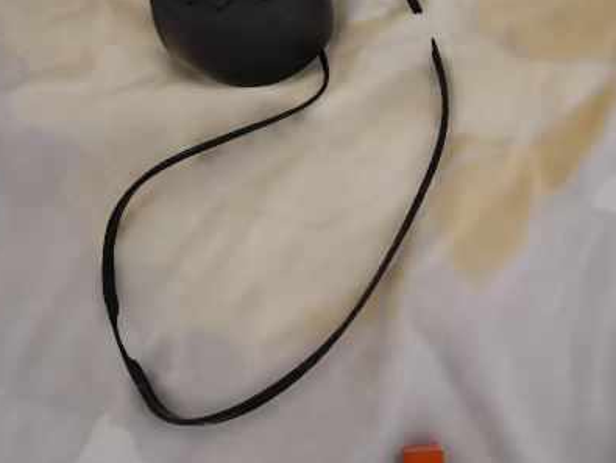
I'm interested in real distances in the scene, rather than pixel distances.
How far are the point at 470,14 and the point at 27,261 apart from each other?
0.263m

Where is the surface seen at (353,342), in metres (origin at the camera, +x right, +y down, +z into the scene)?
(0.026, 0.052, 0.189)

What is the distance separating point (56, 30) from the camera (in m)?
0.273

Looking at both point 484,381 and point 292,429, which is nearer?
point 484,381

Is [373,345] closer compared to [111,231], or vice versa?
[373,345]

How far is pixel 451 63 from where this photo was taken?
21.0 cm

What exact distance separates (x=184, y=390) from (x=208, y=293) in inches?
1.71

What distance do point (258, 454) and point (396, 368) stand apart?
7.0 cm

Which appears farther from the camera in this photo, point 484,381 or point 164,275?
point 164,275

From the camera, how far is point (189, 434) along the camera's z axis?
0.639 ft

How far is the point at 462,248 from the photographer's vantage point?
0.184 metres

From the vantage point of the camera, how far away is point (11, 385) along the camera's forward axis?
22.4 centimetres

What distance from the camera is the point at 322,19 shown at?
0.231 metres

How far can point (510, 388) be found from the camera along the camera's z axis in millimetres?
161

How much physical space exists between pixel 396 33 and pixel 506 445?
209 millimetres

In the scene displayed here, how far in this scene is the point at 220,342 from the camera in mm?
208

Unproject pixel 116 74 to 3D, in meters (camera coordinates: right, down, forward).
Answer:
(-0.096, -0.088, 0.255)
